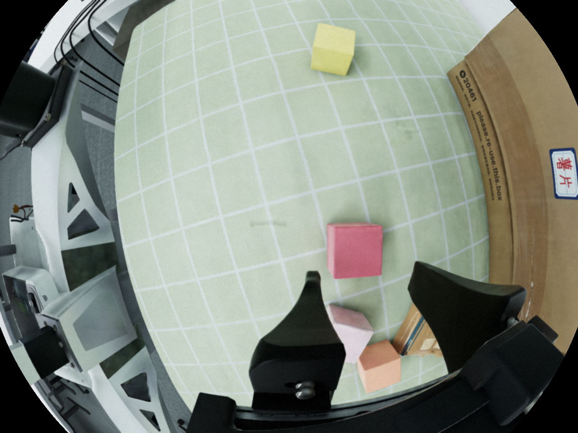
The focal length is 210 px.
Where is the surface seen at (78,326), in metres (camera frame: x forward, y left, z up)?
(0.157, 0.284, -0.149)

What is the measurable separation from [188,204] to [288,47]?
0.182 metres

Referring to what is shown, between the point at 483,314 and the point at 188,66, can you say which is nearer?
the point at 483,314

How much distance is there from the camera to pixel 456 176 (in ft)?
0.552

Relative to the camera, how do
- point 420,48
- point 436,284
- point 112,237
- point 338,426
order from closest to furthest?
point 338,426, point 436,284, point 420,48, point 112,237

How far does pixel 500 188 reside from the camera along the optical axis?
140 millimetres

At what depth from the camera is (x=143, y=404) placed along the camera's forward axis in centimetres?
21.1

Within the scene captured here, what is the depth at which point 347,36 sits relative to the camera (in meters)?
0.133

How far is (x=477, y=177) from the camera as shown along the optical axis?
6.54 inches

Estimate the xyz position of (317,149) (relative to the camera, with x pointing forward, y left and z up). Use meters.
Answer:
(0.171, -0.024, 0.056)

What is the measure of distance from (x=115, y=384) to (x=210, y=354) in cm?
28.9

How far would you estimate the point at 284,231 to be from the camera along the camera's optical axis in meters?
0.172

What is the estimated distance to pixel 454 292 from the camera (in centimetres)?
7.4

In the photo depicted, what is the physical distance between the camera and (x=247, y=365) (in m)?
0.175

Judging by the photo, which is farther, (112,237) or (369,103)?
(112,237)

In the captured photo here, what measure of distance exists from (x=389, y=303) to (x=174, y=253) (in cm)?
20.4

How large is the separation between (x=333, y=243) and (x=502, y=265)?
0.677ft
